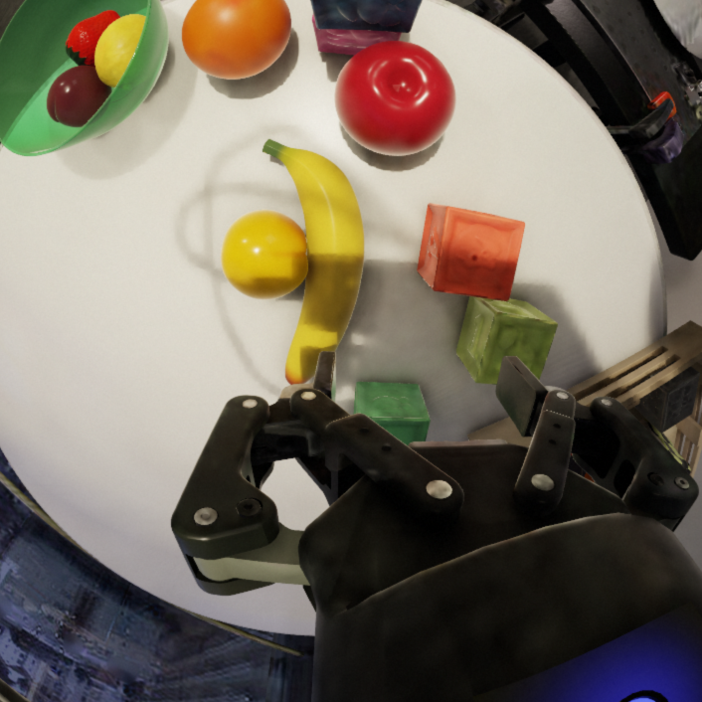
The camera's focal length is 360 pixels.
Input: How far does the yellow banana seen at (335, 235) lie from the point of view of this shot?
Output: 216 millimeters
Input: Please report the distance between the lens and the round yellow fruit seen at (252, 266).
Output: 208 millimeters
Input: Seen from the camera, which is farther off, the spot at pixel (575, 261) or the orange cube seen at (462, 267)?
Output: the spot at pixel (575, 261)
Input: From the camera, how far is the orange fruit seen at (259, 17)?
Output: 137 millimeters
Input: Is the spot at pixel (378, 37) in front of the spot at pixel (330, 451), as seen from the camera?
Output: nope
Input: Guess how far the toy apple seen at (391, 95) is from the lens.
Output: 154 millimeters
